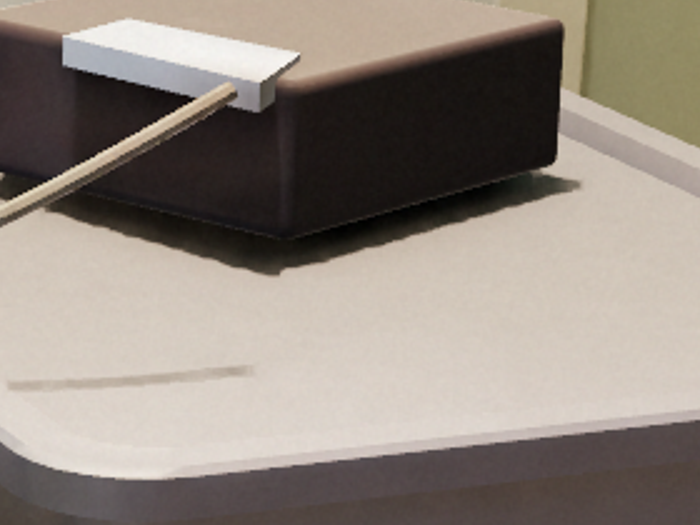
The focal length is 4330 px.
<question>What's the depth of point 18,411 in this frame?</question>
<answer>99.3 cm</answer>
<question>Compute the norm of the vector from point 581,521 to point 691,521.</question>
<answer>3.1 cm</answer>
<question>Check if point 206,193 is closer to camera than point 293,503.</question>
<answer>No</answer>
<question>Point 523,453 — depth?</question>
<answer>99.7 cm</answer>
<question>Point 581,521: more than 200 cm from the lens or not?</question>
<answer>No</answer>
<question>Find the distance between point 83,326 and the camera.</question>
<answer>108.4 cm</answer>
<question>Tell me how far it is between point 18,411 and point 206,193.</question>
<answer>17.5 cm</answer>
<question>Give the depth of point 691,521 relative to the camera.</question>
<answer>104.2 cm</answer>
